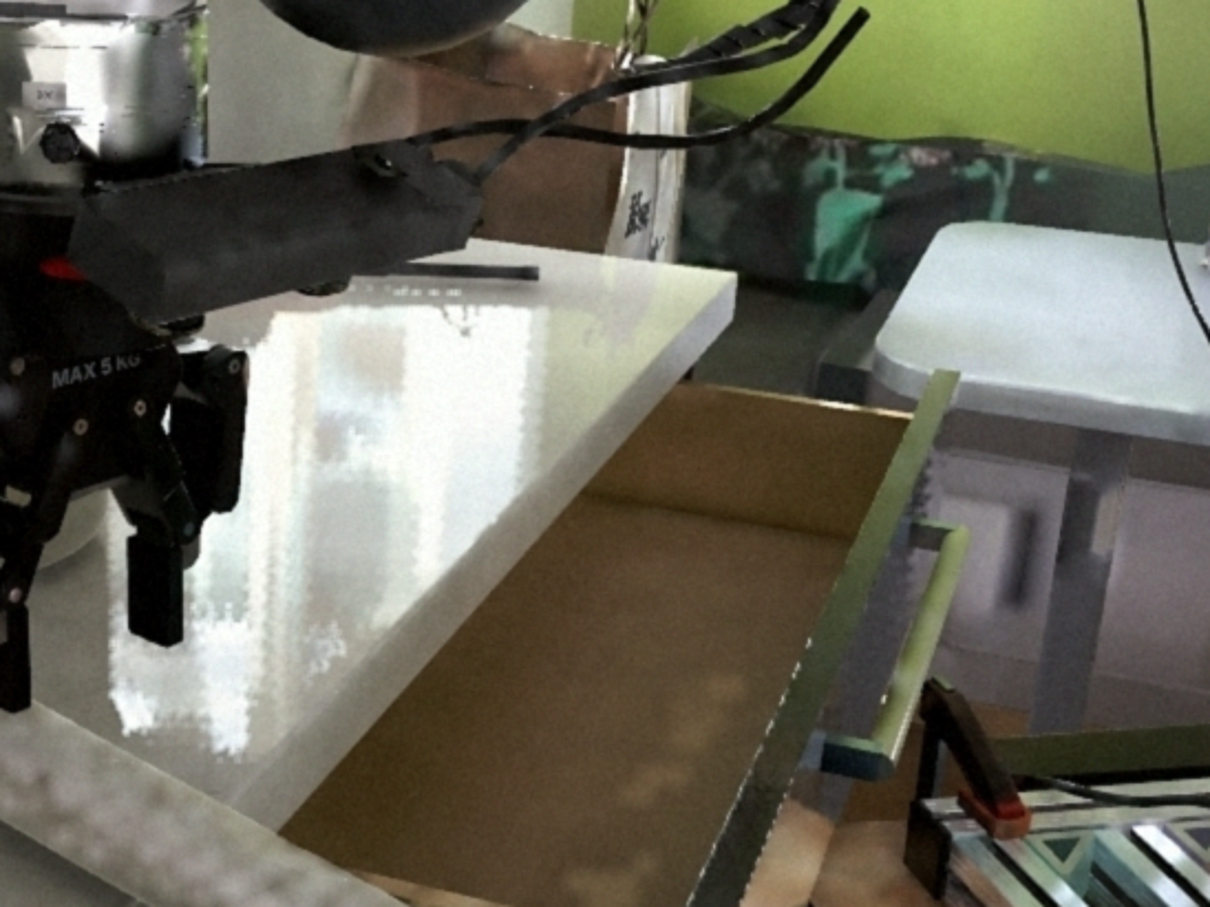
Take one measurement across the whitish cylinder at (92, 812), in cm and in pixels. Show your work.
Real size ~ 4.1 cm
Opposite edges: (66, 858), (127, 752)
Apparent size = sqrt((127 - 66)**2 + (858 - 752)**2) = 122 px
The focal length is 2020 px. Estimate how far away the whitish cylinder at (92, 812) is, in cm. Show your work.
Depth = focal length * real size / apparent size = 2020 * 4.1 / 122 = 67.9 cm
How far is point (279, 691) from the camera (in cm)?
83.1
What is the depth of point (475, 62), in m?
2.133
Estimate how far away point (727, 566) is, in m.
1.430
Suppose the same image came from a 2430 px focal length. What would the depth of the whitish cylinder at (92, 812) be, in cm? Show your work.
Depth = focal length * real size / apparent size = 2430 * 4.1 / 122 = 81.7 cm
